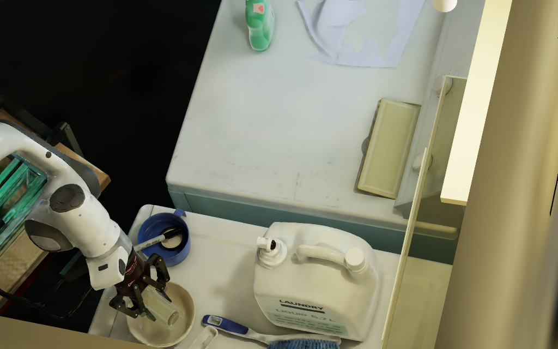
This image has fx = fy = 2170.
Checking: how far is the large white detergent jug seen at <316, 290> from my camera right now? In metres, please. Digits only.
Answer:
4.12
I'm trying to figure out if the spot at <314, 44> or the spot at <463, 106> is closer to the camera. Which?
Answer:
spot at <463, 106>
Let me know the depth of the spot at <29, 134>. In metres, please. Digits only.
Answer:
4.13
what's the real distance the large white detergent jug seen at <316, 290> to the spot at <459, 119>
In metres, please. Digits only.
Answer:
0.65
